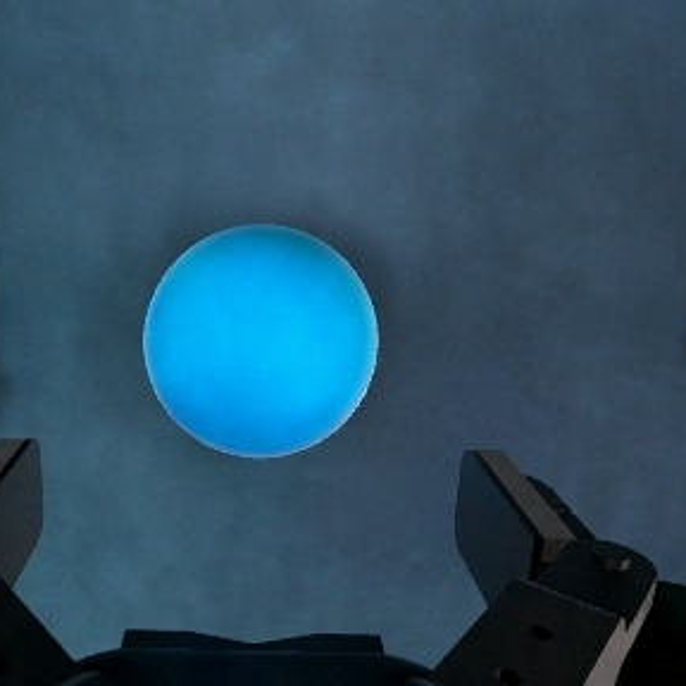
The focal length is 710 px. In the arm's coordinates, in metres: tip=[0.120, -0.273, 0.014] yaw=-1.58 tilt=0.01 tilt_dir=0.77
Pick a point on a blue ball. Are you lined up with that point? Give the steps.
Blue ball: at (258, 303)
Going straight down, the gripper lands at: (251, 434)
Gap right in the image ≈ 0.001 m
Gap up in the image ≈ 0.033 m
Image right, in the arm's axes = (cos(yaw), sin(yaw)) = (cos(-1.58), sin(-1.58)) = (-0.009, -1.000)
Image up, in the arm's axes = (-sin(yaw), cos(yaw)) = (1.000, -0.009)
Move = gap right × image right + gap up × image up = 0.001 × (-0.009, -1.000) + 0.033 × (1.000, -0.009) = (0.033, -0.001) m
New position = tip + move = (0.120, -0.273) + (0.033, -0.001) = (0.153, -0.274) m
Length of the move = √(0.033² + (-0.001)²) = 0.033 m
Lined up (within 0.02 m)? 0.033 ≥ 0.02, so no
